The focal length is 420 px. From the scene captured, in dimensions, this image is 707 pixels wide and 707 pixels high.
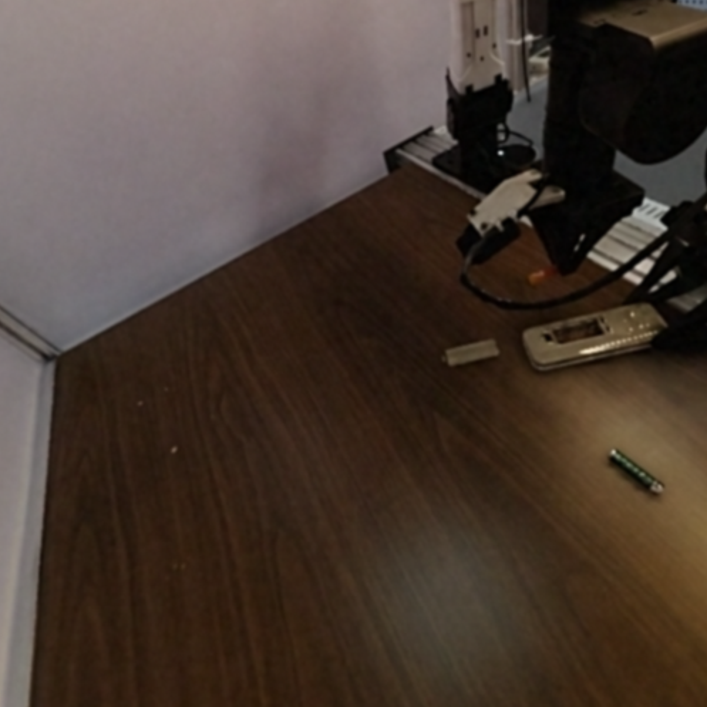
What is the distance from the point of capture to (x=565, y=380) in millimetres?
398

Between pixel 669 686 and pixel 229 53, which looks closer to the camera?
pixel 669 686

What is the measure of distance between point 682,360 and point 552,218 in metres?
0.19

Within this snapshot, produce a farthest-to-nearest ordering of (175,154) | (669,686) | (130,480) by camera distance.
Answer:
(175,154) > (130,480) > (669,686)

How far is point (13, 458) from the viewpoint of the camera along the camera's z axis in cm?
59.0

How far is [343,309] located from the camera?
1.879 feet

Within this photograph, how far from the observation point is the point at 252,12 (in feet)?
2.01

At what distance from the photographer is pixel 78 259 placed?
28.32 inches

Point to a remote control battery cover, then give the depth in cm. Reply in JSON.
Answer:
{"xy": [453, 357], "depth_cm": 45.7}

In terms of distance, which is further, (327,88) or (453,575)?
(327,88)

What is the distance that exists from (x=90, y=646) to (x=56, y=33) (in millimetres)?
693

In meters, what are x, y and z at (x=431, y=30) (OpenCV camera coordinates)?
(0.142, -0.567, 0.719)

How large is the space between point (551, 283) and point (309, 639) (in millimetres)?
437

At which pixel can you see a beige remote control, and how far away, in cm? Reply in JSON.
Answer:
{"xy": [554, 343], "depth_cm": 40.3}

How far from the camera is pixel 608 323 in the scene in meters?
0.40

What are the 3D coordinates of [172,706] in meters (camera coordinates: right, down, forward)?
(-0.138, 0.275, 0.342)

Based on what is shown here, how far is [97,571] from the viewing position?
0.44 meters

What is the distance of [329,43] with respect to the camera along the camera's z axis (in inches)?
26.43

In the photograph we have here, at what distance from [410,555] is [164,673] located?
222 mm
